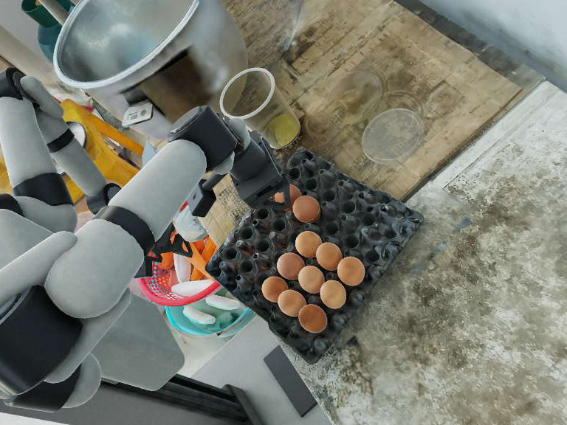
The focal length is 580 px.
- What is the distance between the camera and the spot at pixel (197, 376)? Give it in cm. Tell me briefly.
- It's about 167.8 cm away.
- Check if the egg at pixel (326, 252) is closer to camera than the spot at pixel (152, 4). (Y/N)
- Y
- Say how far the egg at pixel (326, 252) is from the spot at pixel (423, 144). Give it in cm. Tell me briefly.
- 26.6 cm or so.
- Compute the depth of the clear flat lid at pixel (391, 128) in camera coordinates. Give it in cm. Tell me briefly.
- It's roughly 101.2 cm from the lens.
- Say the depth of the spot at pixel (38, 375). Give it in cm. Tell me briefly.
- The spot at pixel (38, 375) sits about 50.5 cm away.
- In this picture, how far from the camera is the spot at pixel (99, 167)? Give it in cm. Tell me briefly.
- Approximately 188.6 cm.
